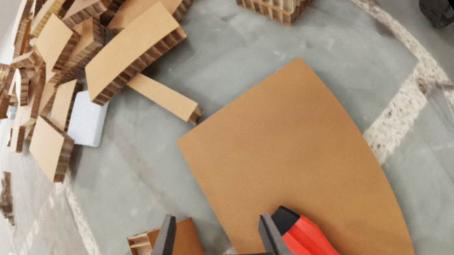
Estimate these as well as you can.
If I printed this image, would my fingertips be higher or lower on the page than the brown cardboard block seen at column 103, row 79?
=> Lower.
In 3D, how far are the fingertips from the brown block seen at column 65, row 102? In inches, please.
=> 16.5 inches.
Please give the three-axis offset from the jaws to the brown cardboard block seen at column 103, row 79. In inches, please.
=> 6.5 inches to the left / 4.6 inches up / 7.0 inches forward.
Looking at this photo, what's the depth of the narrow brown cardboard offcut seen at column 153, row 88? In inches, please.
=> 10.3 inches.
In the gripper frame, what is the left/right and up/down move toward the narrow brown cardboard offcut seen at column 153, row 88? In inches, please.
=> 3.1 inches to the left / 3.7 inches up.
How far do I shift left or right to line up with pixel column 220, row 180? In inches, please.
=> 0.3 inches to the right.
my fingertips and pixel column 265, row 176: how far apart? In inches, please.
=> 3.2 inches.
